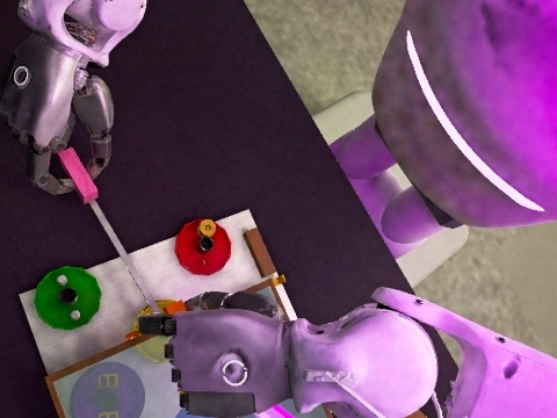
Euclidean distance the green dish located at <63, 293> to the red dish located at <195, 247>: 6.8 inches
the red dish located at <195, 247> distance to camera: 27.0 inches
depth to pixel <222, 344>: 16.4 inches
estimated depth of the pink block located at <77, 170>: 23.9 inches
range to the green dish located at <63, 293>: 23.9 inches
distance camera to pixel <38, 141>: 20.8 inches
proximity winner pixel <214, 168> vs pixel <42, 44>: pixel <42, 44>
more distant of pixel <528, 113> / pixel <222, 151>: pixel <222, 151>
